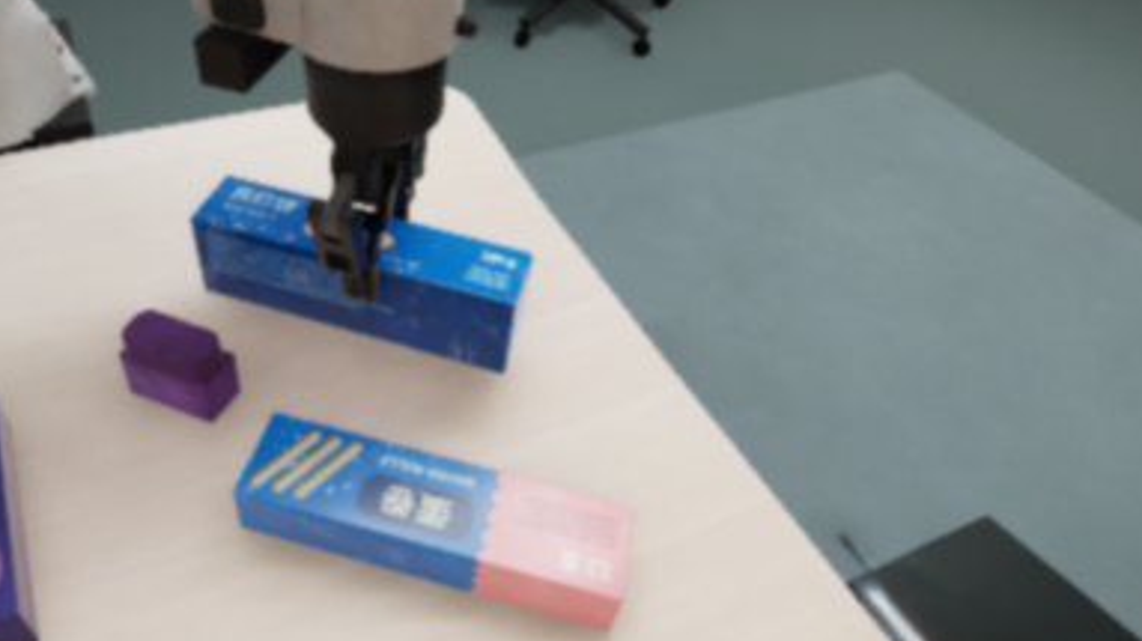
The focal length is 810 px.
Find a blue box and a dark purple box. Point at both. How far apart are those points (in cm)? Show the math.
Blue box: pixel (478, 305), depth ≈ 48.8 cm
Dark purple box: pixel (4, 547), depth ≈ 40.7 cm
Difference across the image ≈ 26.6 cm
Depth difference = 48.8 - 40.7 = 8.1 cm
Total distance = sqrt(difference across the image^2 + depth difference^2) = sqrt(26.6^2 + 8.1^2) = 27.8 cm
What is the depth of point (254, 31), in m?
0.40
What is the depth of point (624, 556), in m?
0.42
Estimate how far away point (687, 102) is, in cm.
230.7
